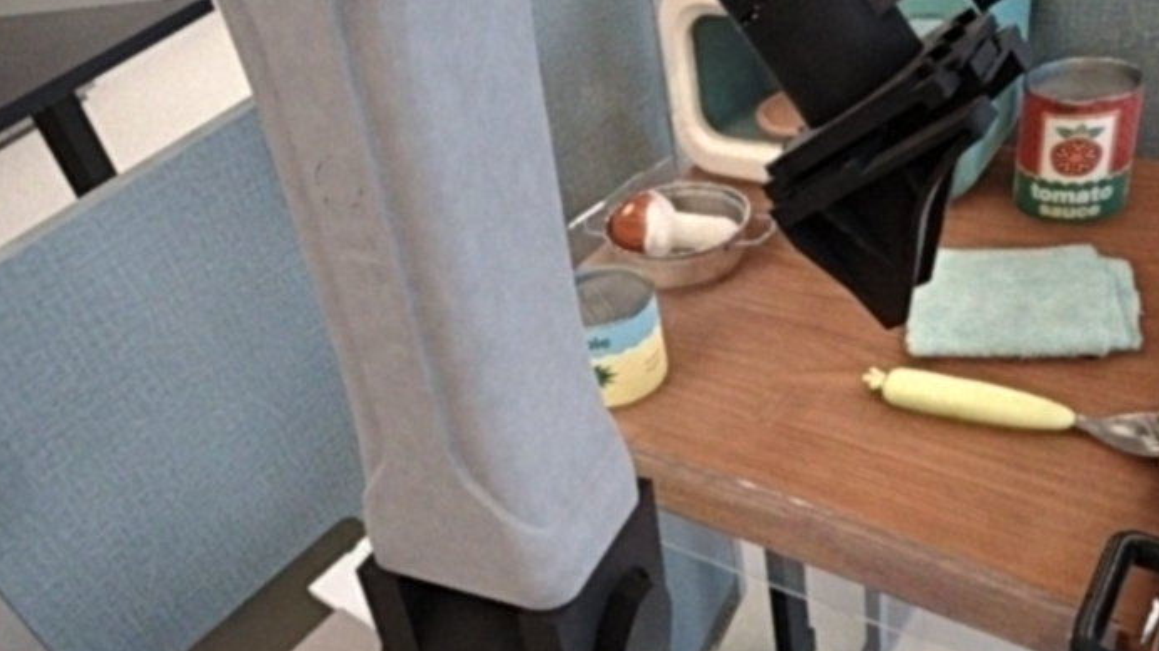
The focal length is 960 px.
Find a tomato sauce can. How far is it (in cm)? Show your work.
Position in the image: (1096, 96)
Edges: (1072, 223), (1085, 58)
Size in pixels = sqrt((1085 - 1072)**2 + (223 - 58)**2) = 166 px
Actual size ~ 10.4 cm
Distance from the camera = focal length * actual size / size in pixels = 960 * 10.4 / 166 = 60.1 cm
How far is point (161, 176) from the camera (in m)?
0.451
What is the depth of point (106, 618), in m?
0.463
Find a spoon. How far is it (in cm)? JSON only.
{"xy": [957, 400], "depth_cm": 48.2}
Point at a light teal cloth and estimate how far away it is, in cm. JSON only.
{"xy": [1004, 297], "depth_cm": 54.3}
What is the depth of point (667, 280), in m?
0.625
